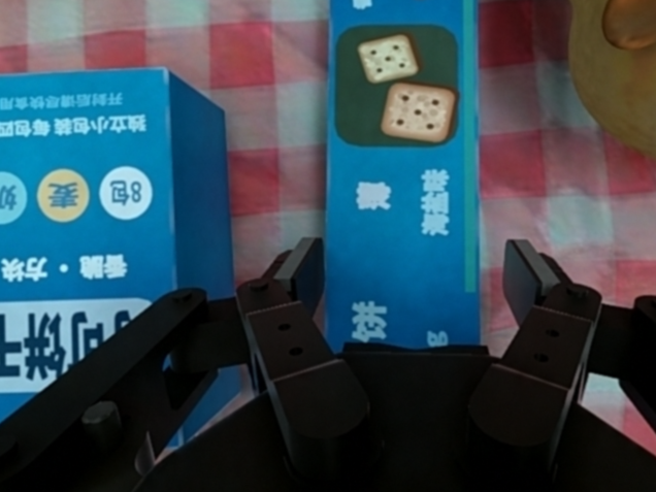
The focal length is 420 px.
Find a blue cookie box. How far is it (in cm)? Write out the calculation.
Location: (428, 41)
Edges: (328, 121), (478, 119)
Apparent span = sqrt((478 - 328)**2 + (121 - 119)**2) = 150 px
Physical span ~ 5.2 cm
Distance = focal length * physical span / apparent span = 420 * 5.2 / 150 = 14.6 cm
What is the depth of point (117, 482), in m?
0.066
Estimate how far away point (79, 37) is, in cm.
20.0
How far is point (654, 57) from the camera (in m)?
0.115
